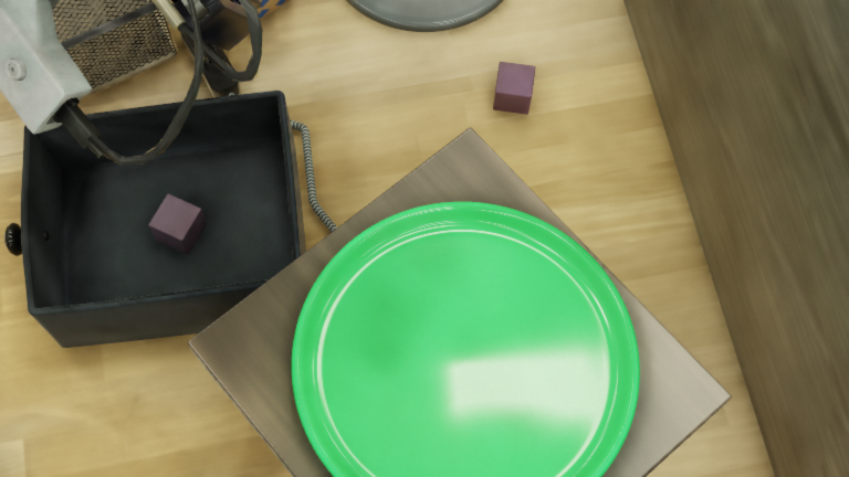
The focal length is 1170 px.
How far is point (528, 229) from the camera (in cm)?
62.4
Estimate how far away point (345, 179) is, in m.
0.804
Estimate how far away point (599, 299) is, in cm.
61.2
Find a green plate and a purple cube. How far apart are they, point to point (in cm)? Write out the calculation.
Green plate: pixel (516, 311), depth ≈ 60.7 cm
Purple cube: pixel (513, 96), depth ≈ 80.4 cm
Offset across the image ≈ 13.6 cm
Depth offset = 80.4 - 60.7 = 19.7 cm
Total distance = √(offset across the image² + depth offset²) = √(13.6² + 19.7²) = 23.9 cm
